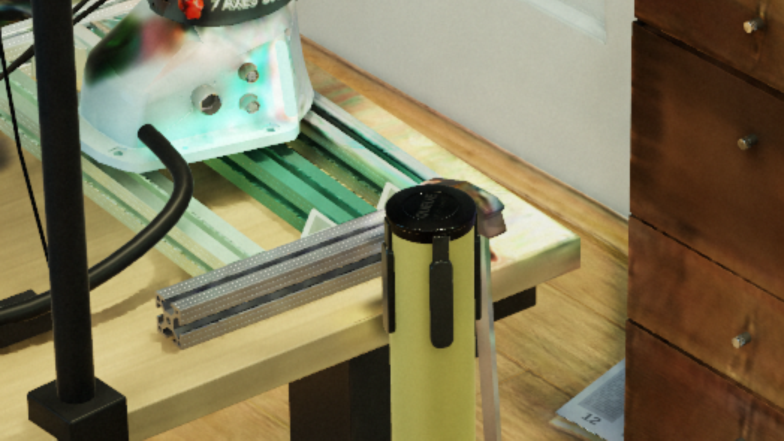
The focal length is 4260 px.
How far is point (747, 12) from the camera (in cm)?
404.4
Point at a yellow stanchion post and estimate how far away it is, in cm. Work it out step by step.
Location: (440, 344)
Endpoints: (383, 312), (481, 312)
Size in the image = 481 - 383 = 98 px
Actual size ≈ 7.3 cm
Distance = focal length · actual size / size in the image = 4260 · 7.3 / 98 = 317.3 cm
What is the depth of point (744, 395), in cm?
424.6
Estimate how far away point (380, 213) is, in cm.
353.3
